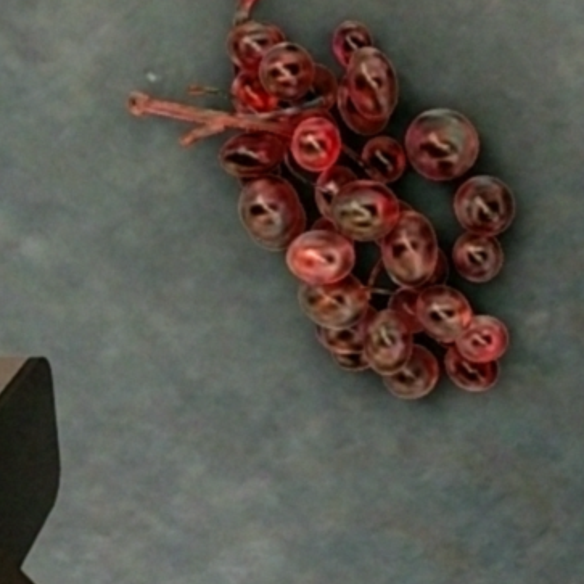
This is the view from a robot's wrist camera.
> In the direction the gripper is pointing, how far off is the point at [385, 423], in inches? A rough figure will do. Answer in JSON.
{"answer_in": 7}
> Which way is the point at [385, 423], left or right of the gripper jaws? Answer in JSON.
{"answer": "right"}
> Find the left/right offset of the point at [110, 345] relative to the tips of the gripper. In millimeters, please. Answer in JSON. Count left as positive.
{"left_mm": 82}
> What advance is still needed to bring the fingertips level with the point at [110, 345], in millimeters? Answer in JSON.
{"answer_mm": 186}
